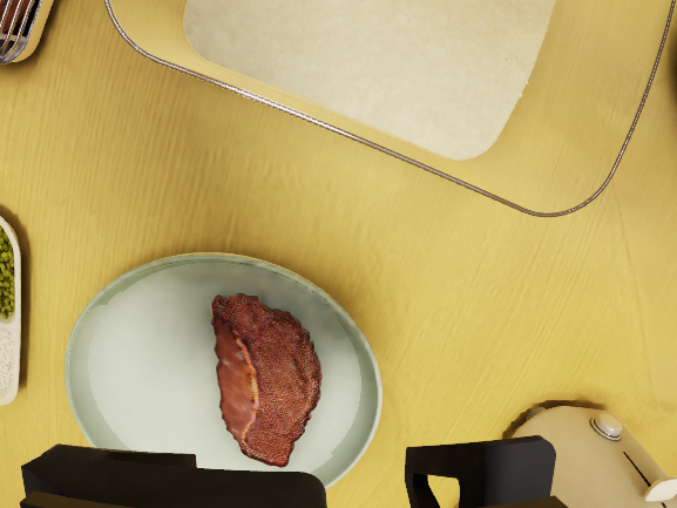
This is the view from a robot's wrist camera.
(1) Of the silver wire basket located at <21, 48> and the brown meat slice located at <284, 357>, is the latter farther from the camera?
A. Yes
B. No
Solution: A.
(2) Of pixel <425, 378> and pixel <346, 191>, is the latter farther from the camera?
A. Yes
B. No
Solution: B.
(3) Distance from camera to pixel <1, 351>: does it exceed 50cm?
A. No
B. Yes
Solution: A.
